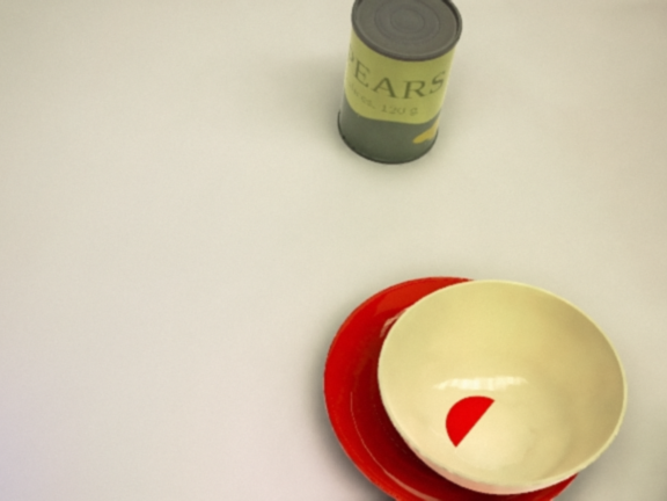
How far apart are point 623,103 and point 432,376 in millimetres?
179

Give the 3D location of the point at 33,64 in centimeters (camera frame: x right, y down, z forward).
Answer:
(-13.0, -8.0, 51.4)

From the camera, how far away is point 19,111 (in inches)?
19.56

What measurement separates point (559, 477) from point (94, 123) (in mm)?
245

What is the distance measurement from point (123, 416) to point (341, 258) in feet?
0.350

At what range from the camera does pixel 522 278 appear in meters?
0.468

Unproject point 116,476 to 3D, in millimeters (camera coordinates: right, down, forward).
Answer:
(-73, 76, 403)

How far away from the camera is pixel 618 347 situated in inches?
17.84

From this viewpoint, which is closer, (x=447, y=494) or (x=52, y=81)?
(x=447, y=494)

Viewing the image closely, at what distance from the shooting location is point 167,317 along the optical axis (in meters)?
0.443

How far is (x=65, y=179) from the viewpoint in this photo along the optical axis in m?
0.478

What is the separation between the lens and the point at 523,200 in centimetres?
49.3

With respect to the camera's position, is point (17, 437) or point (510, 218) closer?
point (17, 437)

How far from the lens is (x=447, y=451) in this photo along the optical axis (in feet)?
1.359

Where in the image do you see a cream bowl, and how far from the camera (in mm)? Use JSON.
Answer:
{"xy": [520, 364], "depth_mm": 431}

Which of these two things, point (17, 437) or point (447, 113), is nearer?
point (17, 437)

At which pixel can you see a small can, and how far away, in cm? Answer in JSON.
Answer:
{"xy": [409, 37], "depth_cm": 45.6}

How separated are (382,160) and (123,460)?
6.63 inches

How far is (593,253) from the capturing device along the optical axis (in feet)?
1.573
